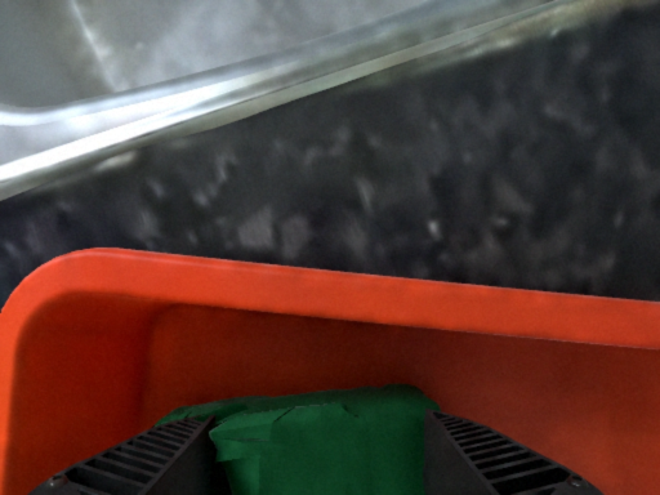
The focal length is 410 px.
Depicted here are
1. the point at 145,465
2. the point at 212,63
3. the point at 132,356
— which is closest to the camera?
the point at 145,465

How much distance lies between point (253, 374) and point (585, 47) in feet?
0.632

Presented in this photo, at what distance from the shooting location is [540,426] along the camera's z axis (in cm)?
16.3

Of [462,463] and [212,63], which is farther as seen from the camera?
[212,63]

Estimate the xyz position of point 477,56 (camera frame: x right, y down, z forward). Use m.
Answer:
(0.062, -0.080, 0.169)

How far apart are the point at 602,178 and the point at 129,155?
7.73 inches

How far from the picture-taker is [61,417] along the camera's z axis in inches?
4.75

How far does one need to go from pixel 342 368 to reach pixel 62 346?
0.096m

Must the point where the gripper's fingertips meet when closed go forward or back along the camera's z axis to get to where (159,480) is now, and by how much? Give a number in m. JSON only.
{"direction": "back", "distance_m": 0.046}

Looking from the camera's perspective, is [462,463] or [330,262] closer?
[462,463]

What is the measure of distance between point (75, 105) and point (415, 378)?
0.182m

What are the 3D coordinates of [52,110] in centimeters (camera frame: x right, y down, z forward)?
(-11.7, -5.8, 17.1)

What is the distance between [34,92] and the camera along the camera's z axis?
25.7 centimetres

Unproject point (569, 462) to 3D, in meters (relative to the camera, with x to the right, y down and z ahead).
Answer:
(0.096, 0.086, 0.163)

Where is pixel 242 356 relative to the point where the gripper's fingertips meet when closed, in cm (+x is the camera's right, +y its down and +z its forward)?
(-3.2, -2.0, 3.0)

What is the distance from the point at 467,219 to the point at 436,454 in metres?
0.092

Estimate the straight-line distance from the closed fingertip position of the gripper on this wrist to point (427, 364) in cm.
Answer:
5.5

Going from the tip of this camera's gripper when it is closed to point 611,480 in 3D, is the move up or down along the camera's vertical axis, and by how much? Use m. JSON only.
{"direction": "down", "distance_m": 0.030}

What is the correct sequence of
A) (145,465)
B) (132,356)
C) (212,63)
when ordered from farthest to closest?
(212,63) > (132,356) > (145,465)

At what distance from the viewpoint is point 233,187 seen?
16.8 cm

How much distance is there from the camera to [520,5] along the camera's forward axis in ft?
0.556

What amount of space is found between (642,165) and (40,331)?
0.224 m

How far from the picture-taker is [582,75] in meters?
0.169

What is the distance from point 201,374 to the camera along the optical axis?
163 mm

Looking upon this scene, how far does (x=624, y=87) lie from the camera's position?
0.169 metres

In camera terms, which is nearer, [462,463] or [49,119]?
[462,463]

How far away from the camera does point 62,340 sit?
11.9cm
